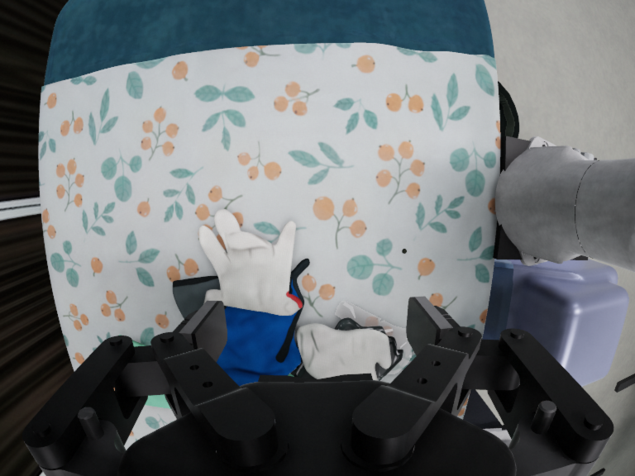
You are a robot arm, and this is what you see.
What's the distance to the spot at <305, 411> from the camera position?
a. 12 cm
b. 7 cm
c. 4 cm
b
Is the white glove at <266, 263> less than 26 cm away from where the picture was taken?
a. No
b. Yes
a
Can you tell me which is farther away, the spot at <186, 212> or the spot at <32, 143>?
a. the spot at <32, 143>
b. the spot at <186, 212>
a
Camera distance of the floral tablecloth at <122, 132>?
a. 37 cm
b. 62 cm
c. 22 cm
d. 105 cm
a
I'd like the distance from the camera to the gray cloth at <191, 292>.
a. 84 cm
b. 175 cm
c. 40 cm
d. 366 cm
c
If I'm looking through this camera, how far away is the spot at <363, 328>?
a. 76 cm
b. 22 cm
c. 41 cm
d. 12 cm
c
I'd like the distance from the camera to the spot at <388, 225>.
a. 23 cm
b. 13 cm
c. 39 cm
c
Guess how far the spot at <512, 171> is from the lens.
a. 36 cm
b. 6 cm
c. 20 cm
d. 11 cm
a
